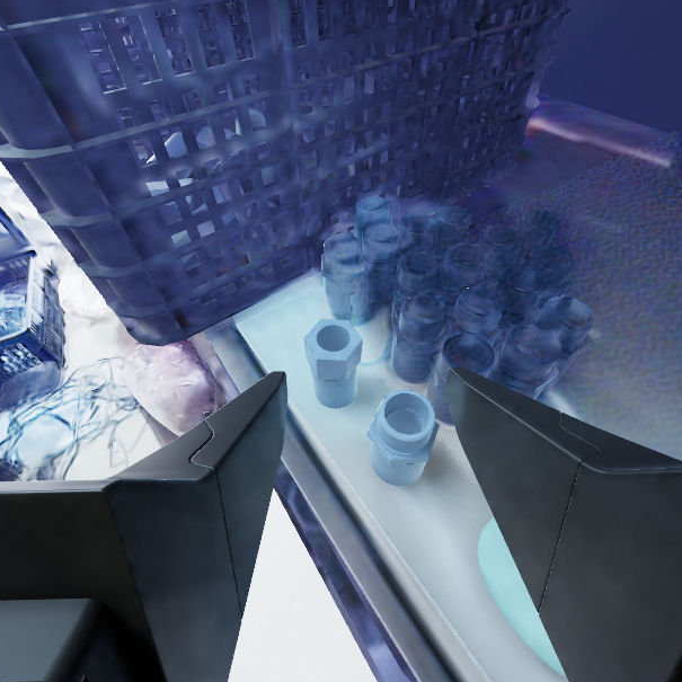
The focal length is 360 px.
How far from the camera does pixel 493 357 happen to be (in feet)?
0.608

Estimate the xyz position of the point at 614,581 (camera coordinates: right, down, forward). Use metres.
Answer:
(0.040, 0.034, 0.055)

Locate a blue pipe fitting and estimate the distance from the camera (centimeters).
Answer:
(410, 417), 19.6 centimeters

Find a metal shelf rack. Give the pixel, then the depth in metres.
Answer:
(392, 589), 0.181 metres

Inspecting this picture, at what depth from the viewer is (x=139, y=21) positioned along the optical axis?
35.1 centimetres

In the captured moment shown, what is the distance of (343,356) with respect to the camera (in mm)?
190

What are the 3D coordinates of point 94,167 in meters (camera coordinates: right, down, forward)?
(-0.124, -0.088, 0.175)

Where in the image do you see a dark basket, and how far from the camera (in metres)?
(56, 111), 0.154 metres

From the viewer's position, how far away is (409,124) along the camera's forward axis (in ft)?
0.916

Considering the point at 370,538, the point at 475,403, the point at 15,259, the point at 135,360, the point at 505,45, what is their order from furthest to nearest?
the point at 15,259, the point at 135,360, the point at 505,45, the point at 370,538, the point at 475,403

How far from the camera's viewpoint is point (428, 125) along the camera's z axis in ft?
0.958

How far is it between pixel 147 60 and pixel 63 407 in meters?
0.977

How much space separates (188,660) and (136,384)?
924 millimetres

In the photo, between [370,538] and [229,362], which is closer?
[370,538]

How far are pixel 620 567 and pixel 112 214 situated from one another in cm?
23.2

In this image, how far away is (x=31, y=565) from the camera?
1.49 inches

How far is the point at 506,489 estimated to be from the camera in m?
0.081

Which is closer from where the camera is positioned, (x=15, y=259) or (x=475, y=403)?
(x=475, y=403)

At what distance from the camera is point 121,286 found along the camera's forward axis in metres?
0.232

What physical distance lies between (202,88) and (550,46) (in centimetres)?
31.5
